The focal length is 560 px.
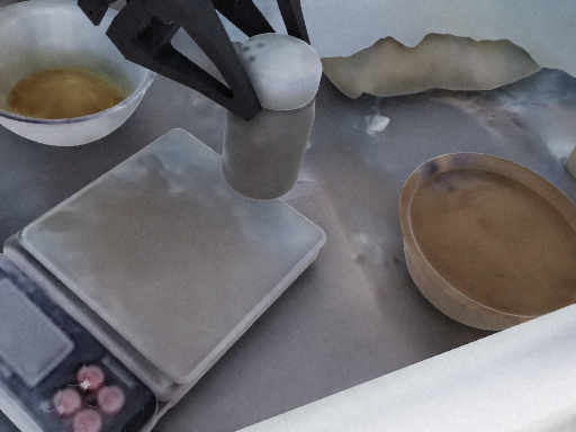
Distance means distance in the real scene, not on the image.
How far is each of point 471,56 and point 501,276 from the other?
0.247m

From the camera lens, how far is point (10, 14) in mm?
448

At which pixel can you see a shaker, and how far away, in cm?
(272, 161), 32.6 cm

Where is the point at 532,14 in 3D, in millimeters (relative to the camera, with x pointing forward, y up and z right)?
(583, 210, 254)

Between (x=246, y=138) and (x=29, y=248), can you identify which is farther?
(x=29, y=248)

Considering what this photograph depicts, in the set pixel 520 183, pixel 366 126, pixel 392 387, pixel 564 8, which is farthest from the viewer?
pixel 564 8

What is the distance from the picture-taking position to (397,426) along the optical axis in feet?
0.365

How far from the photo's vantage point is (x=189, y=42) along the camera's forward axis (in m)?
0.572

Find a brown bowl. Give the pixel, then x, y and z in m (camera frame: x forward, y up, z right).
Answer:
(468, 311), at (0.379, -0.064, 0.122)

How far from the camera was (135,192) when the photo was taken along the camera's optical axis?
39.2 cm

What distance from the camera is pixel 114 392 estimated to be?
0.315 metres

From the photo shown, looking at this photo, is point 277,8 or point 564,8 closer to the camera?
point 277,8

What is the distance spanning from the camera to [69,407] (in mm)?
310

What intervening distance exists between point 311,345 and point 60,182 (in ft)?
0.757

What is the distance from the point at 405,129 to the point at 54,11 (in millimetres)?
328

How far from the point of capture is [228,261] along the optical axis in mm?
371

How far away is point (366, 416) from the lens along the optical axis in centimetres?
11.0

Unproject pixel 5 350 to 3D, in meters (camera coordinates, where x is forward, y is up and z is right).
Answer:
(0.323, -0.077, -0.163)

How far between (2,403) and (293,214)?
0.214 metres
